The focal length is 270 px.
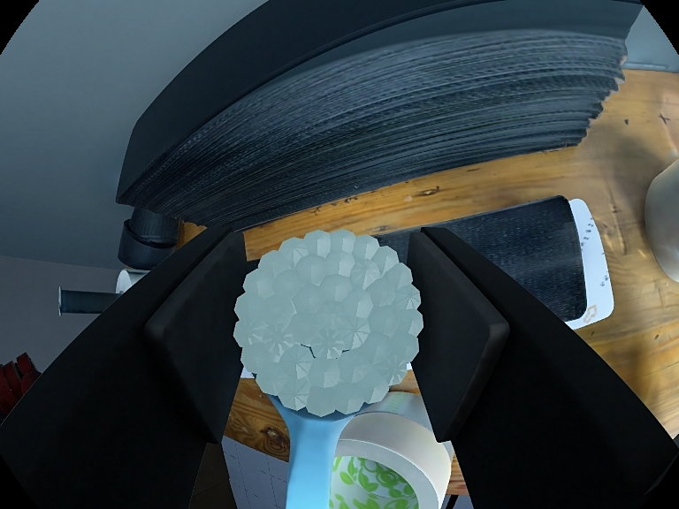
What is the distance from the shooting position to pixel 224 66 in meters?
0.136

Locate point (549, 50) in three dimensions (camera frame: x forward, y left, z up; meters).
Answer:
(0.080, -0.107, 0.104)

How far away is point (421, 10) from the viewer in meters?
0.075

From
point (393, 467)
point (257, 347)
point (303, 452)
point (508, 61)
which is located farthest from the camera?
point (393, 467)

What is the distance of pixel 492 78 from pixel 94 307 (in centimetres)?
48.1

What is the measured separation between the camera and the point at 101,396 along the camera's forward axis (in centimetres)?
1.6

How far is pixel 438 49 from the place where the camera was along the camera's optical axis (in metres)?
0.097

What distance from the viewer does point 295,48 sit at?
0.104m

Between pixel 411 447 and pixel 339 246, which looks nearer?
pixel 339 246

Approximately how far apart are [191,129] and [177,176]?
0.075 m

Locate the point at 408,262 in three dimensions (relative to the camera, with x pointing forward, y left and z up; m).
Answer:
(0.062, -0.016, -0.002)

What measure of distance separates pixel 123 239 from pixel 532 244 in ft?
1.739

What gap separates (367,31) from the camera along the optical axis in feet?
0.289

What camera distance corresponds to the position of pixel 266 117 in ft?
0.478

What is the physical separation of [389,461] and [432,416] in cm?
13.0

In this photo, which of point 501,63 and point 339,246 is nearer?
point 339,246

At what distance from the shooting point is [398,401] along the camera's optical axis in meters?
0.196
